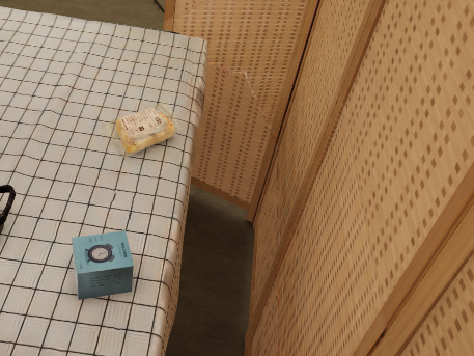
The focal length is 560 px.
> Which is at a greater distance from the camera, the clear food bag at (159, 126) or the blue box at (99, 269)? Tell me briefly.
The clear food bag, I'd say.
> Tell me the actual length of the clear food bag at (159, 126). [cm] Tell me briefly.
I'd say 13.6 centimeters.
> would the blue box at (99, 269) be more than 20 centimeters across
no
